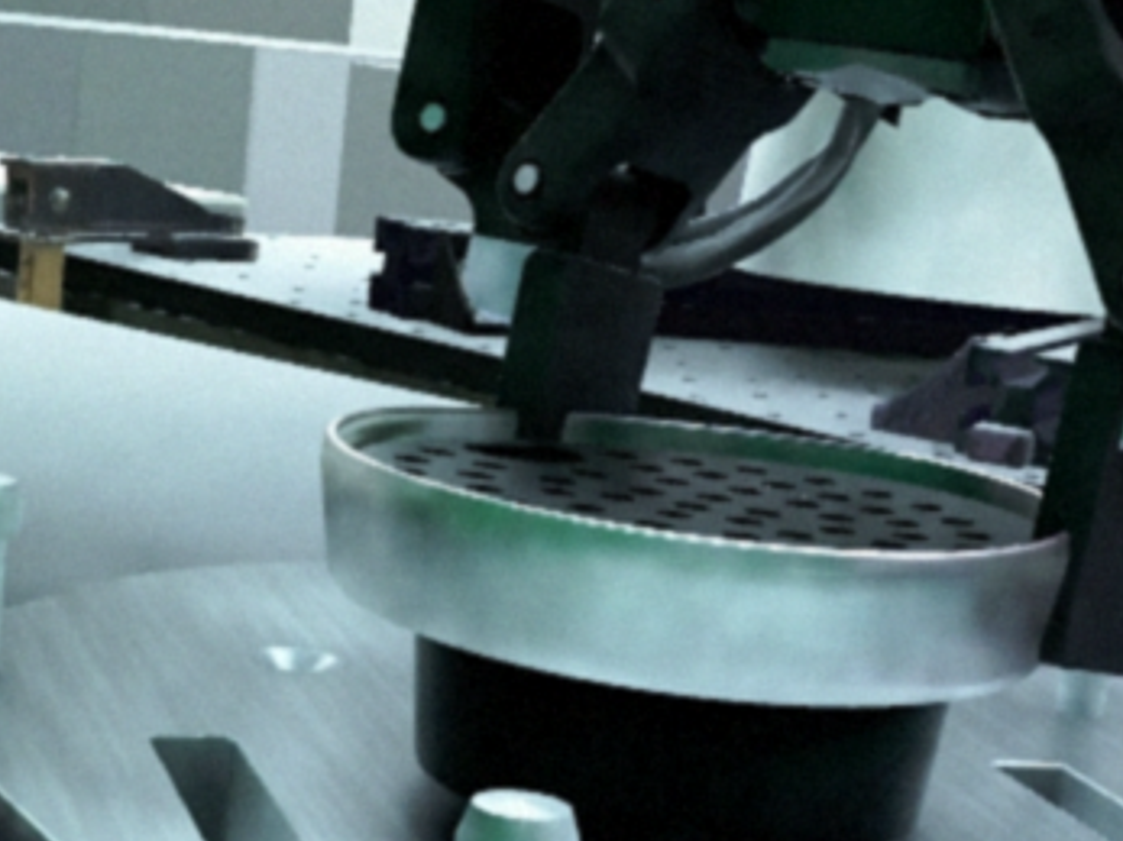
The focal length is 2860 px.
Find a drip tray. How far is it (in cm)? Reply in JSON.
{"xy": [839, 687], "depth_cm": 30.2}
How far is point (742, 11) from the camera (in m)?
0.356
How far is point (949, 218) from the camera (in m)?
0.906
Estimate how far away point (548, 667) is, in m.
0.302
